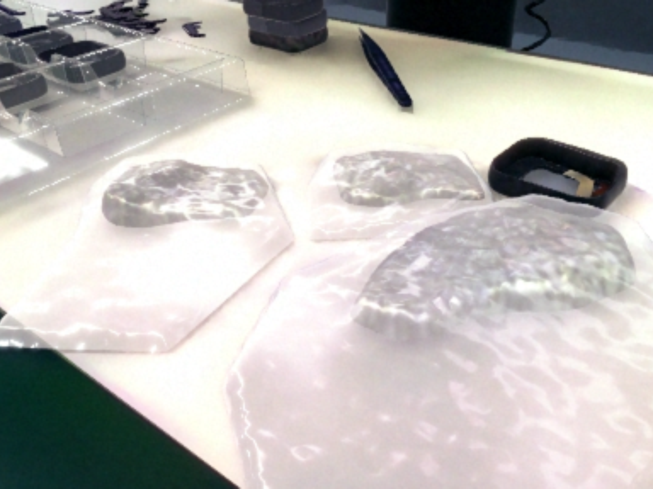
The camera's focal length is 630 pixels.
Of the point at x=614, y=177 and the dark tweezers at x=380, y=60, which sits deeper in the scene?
the dark tweezers at x=380, y=60
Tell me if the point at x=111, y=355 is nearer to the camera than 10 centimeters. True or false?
false
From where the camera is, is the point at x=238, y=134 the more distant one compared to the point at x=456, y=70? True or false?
false
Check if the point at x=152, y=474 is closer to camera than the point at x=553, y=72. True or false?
true
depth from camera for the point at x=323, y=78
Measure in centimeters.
42.1 centimeters
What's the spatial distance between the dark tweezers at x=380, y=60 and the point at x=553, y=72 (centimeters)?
11.5 centimeters
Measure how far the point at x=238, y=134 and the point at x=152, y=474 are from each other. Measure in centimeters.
21.7 centimeters
